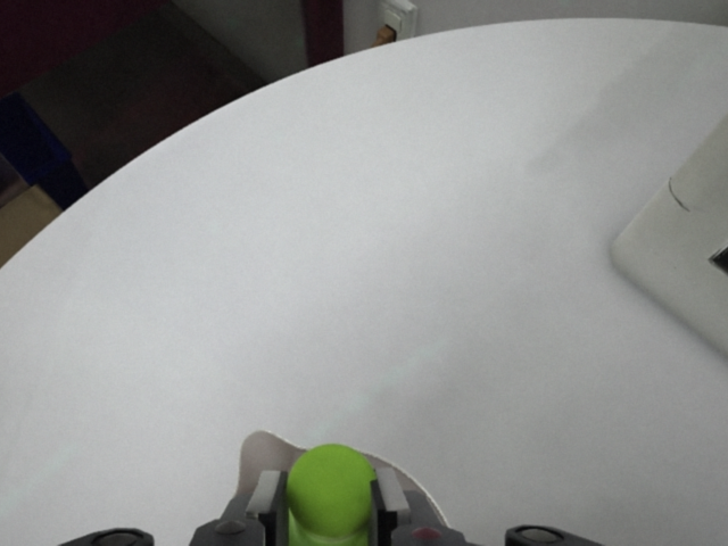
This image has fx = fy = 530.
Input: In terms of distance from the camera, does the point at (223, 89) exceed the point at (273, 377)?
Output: Yes.
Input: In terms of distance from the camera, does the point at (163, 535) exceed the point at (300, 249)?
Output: No.
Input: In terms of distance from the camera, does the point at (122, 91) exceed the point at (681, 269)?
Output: Yes.
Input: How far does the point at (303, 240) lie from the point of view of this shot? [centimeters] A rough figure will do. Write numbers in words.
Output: Thirty-two centimetres.
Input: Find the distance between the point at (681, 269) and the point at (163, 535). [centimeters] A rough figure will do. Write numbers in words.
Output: Twenty-eight centimetres.
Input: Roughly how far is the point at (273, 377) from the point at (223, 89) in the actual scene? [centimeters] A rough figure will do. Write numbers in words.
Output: One hundred twenty-eight centimetres.
